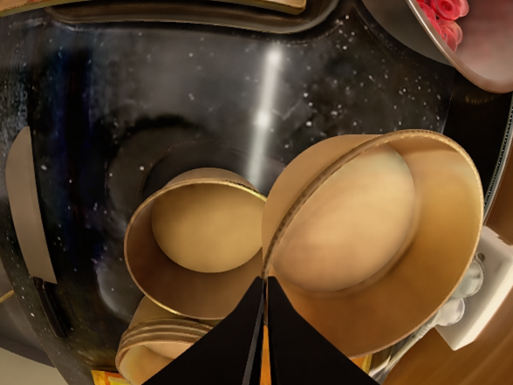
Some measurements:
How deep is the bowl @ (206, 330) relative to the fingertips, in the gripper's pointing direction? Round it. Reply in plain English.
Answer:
Around 3 inches to go.
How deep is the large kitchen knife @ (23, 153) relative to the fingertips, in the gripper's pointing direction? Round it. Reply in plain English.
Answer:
Around 4 inches to go.
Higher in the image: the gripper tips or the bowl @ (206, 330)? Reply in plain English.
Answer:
In the image, the gripper tips appear higher than the bowl @ (206, 330).
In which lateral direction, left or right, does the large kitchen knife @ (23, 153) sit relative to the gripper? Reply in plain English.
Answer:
The large kitchen knife @ (23, 153)? left.
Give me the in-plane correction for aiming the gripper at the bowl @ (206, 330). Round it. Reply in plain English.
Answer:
2 inches left and 5 inches down to line up with the bowl @ (206, 330).
